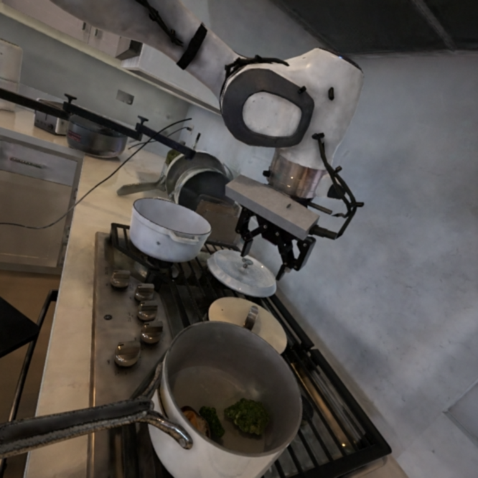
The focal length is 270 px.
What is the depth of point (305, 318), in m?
0.815
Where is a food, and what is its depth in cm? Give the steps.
Location: (244, 409)
Edges: (236, 402), (264, 427)
Size in pixels = √((264 − 236)² + (427 − 402)²) = 38 px
Physical size ≈ 5.3 cm
Distance = focal length × physical size ÷ size in pixels = 270 × 5.3 ÷ 38 = 37.7 cm
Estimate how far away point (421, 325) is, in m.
0.560
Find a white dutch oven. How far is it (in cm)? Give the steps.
Location: (172, 233)
Edges: (132, 214), (201, 247)
Size in pixels = √((201 − 132)² + (247 − 214)²) = 76 px
Physical size ≈ 21.1 cm
Distance = focal length × physical size ÷ size in pixels = 270 × 21.1 ÷ 76 = 75.0 cm
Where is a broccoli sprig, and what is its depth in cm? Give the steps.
Location: (211, 422)
Edges: (204, 406), (222, 436)
Size in pixels = √((222 − 204)² + (436 − 406)²) = 35 px
Physical size ≈ 4.7 cm
Distance = focal length × physical size ÷ size in pixels = 270 × 4.7 ÷ 35 = 36.3 cm
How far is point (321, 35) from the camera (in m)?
0.783
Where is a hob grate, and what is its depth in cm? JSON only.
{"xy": [355, 461], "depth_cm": 46.3}
